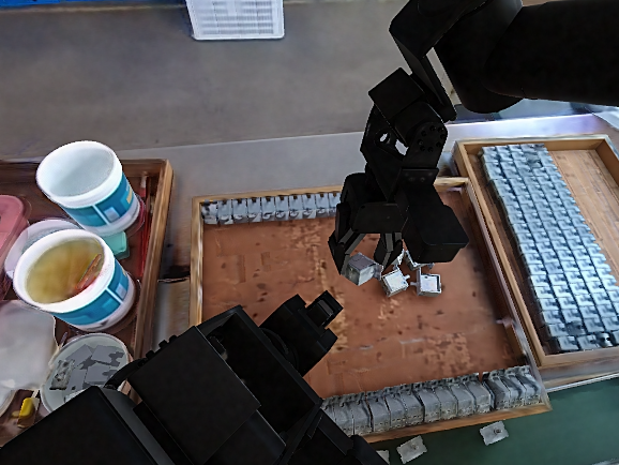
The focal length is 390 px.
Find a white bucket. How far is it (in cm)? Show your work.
Location: (116, 210)
Edge pixels: (70, 215), (120, 164)
Span in pixels = sqrt((120 - 70)^2 + (215 - 164)^2) = 71 px
Physical span ≈ 12.0 cm
Distance from the camera = focal length * physical span / span in pixels = 390 * 12.0 / 71 = 65.9 cm
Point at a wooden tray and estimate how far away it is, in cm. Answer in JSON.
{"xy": [138, 349], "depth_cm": 61.0}
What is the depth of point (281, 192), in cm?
68.8
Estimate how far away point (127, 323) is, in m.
0.666
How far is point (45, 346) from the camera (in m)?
0.600
